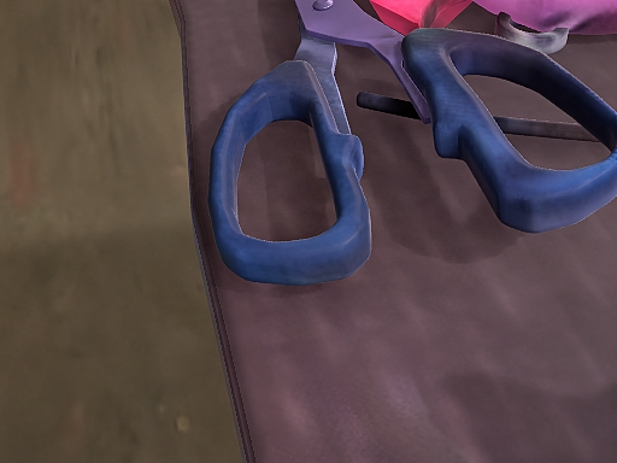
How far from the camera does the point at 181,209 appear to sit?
52.27 inches

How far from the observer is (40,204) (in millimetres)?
1335

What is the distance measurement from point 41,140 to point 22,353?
17.19 inches

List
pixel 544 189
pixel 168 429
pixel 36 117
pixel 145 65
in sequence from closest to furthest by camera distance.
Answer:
1. pixel 544 189
2. pixel 168 429
3. pixel 36 117
4. pixel 145 65

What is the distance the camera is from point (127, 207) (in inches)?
52.34

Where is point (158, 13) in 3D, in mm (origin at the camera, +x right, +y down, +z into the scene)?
(-278, -403, 1748)

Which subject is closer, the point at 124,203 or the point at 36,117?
the point at 124,203

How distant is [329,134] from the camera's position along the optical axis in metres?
0.22

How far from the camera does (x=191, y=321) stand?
1167 mm

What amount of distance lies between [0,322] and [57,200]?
0.776ft

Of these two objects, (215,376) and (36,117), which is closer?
(215,376)

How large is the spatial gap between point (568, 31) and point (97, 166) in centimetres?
119.2

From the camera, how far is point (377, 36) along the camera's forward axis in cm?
25.0

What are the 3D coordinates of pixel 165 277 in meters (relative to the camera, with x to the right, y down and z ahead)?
(-0.185, 0.060, 1.224)

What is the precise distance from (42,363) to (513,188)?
1.00 meters

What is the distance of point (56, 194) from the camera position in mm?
1351

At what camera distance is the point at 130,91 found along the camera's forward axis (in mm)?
1553

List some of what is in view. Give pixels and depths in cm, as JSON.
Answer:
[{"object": "blue-handled scissors", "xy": [317, 101], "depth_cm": 22.7}]
